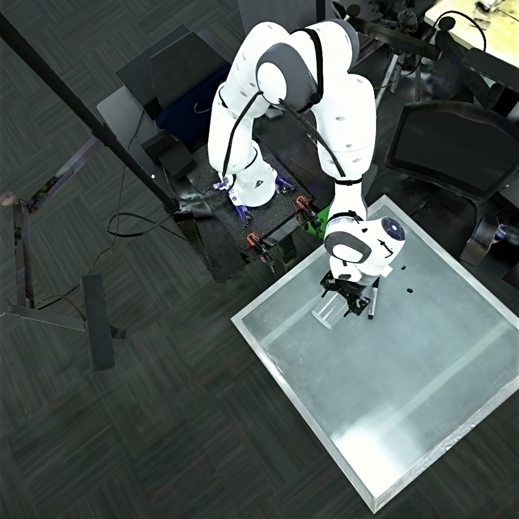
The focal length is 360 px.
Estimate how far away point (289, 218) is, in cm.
123.9
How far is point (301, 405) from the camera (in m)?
1.046
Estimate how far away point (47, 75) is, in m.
0.726
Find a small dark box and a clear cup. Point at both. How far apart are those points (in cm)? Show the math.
Small dark box: at (172, 157), depth ≈ 134.7 cm
Clear cup: at (329, 318), depth ≈ 103.0 cm
Offset in the image plane ≈ 76.7 cm
Depth offset = 134.7 − 103.0 = 31.7 cm
Straight-line distance = √(offset in the image plane² + depth offset²) = √(76.7² + 31.7²) = 83.0 cm
